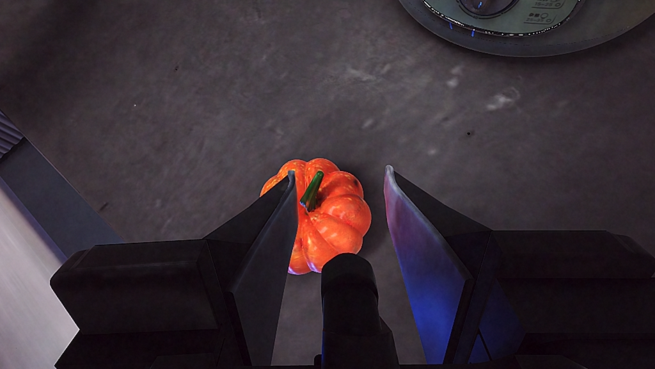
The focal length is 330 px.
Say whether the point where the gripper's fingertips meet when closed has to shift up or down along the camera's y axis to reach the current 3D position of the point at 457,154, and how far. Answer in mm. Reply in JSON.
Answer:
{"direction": "up", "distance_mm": 24}

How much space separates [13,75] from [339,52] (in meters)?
0.37

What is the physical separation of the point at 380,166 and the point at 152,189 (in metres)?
0.20

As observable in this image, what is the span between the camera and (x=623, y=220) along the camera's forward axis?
0.23m

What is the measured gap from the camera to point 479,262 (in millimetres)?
64

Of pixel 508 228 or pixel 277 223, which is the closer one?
pixel 277 223

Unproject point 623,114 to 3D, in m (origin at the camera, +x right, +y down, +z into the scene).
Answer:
(0.236, -0.056, 0.263)

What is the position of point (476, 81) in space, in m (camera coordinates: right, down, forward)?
(0.132, -0.091, 0.293)

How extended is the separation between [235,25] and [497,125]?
28.4 cm

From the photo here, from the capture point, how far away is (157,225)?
28.3 centimetres

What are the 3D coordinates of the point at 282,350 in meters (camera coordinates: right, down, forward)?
(-0.032, 0.117, 0.234)

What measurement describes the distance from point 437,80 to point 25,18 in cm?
50.4

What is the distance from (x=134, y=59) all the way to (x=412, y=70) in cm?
29.5

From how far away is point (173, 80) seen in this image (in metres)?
0.34

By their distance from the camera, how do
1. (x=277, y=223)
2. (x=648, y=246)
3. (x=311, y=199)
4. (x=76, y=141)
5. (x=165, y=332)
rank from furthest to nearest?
(x=76, y=141)
(x=648, y=246)
(x=311, y=199)
(x=277, y=223)
(x=165, y=332)

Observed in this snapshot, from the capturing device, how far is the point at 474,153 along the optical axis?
26.8 cm

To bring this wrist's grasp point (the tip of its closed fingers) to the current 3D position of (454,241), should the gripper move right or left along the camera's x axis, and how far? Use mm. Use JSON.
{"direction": "right", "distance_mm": 24}

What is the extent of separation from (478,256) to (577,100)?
0.937 ft

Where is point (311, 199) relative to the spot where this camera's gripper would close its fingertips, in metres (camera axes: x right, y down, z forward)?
(-0.015, 0.010, 0.068)

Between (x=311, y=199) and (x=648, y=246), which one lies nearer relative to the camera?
(x=311, y=199)

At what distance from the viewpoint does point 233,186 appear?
0.29 m

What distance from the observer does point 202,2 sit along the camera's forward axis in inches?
15.00

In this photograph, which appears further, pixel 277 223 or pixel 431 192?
pixel 431 192

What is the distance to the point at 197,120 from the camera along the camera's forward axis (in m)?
0.32

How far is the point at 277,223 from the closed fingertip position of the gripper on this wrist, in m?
0.04

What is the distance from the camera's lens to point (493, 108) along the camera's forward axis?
0.28 m

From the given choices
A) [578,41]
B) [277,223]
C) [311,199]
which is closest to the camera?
[277,223]
